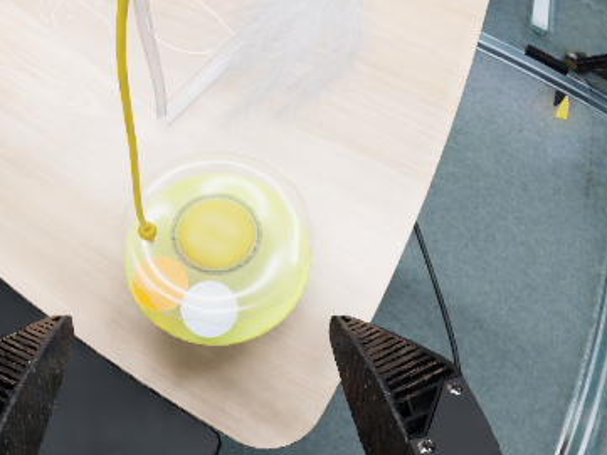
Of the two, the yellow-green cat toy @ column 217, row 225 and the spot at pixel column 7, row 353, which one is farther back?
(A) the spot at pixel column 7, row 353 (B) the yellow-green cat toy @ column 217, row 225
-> B
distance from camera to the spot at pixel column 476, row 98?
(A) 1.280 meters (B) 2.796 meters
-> A
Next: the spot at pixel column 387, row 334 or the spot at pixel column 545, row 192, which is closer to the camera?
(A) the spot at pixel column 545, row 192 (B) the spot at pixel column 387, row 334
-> B
